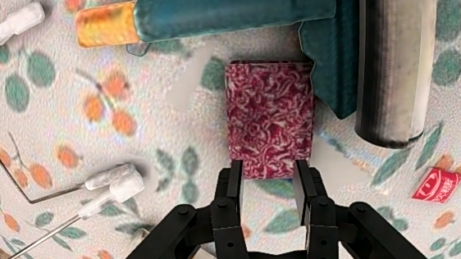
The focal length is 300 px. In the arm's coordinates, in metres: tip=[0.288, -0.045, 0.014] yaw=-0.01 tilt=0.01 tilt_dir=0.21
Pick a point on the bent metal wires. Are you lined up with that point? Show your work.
Bent metal wires: at (121, 191)
Going straight down, the gripper lands at: (266, 149)
Offset right in the image ≈ -0.107 m
Offset up in the image ≈ -0.028 m
Image right, in the arm's axes = (cos(yaw), sin(yaw)) = (cos(-0.01), sin(-0.01)) = (1.000, -0.010)
Image up, in the arm's axes = (-sin(yaw), cos(yaw)) = (0.010, 1.000)
Move = offset right × image right + offset up × image up = -0.107 × (1.000, -0.010) + (-0.028) × (0.010, 1.000) = (-0.107, -0.027) m
New position = tip + move = (0.288, -0.045) + (-0.107, -0.027) = (0.181, -0.072) m
Length of the move = √((-0.107)² + (-0.027)²) = 0.110 m
Lined up (within 0.02 m)? 0.110 ≥ 0.02, so no
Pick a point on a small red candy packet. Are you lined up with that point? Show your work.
Small red candy packet: at (445, 188)
Going straight down, the gripper lands at: (266, 149)
Offset right in the image ≈ 0.165 m
Offset up in the image ≈ -0.048 m
Image right, in the arm's axes = (cos(yaw), sin(yaw)) = (cos(-0.01), sin(-0.01)) = (1.000, -0.010)
Image up, in the arm's axes = (-sin(yaw), cos(yaw)) = (0.010, 1.000)
Move = offset right × image right + offset up × image up = 0.165 × (1.000, -0.010) + (-0.048) × (0.010, 1.000) = (0.165, -0.050) m
New position = tip + move = (0.288, -0.045) + (0.165, -0.050) = (0.453, -0.095) m
Length of the move = √(0.165² + (-0.050)²) = 0.172 m
Lined up (within 0.02 m)? 0.172 ≥ 0.02, so no
